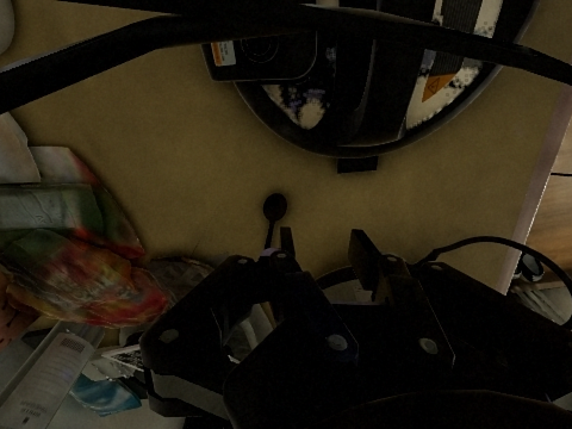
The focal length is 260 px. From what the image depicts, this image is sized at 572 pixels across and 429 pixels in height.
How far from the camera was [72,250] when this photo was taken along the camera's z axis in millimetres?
324

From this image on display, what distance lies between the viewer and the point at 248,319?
46.9 cm

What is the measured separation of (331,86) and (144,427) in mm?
1062

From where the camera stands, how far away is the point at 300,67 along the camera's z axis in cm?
19.8

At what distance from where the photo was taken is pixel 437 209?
0.34 metres

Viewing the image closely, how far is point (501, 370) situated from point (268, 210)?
0.905 feet

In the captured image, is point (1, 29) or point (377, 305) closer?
point (377, 305)

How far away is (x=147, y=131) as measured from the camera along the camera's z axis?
0.917 ft

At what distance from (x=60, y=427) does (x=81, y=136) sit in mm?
677

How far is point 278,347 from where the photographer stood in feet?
0.25

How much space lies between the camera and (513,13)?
0.19 metres

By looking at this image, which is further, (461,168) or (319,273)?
(319,273)

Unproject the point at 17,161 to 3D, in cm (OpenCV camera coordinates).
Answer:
(-30.0, -5.9, 27.3)

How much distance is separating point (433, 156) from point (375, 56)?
0.18 metres

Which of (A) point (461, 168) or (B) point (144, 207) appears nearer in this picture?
(A) point (461, 168)

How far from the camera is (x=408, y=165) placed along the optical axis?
305mm

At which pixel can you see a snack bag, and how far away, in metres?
(73,286), 0.334 metres

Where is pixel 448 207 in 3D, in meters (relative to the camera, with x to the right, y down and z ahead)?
(0.209, -0.009, 0.338)

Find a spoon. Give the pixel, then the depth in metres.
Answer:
(274, 205), 0.331 metres
